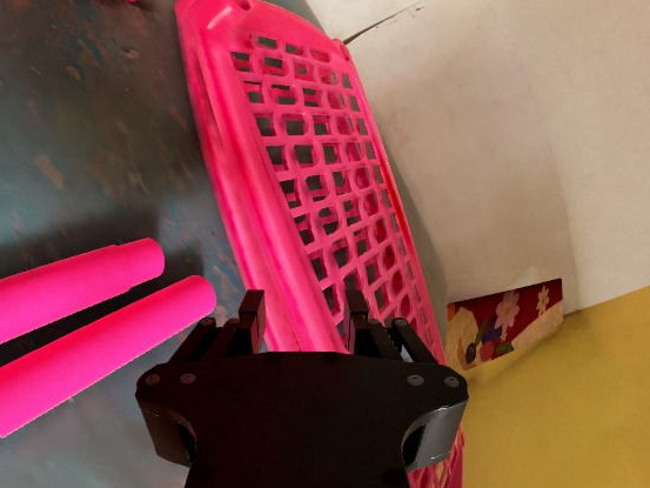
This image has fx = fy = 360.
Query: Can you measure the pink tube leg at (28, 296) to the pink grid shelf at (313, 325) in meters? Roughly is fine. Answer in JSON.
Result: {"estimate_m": 0.18}
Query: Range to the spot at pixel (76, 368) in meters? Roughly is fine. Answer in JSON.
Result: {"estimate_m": 0.12}
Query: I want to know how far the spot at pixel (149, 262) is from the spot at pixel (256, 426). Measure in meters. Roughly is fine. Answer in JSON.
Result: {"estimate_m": 0.13}
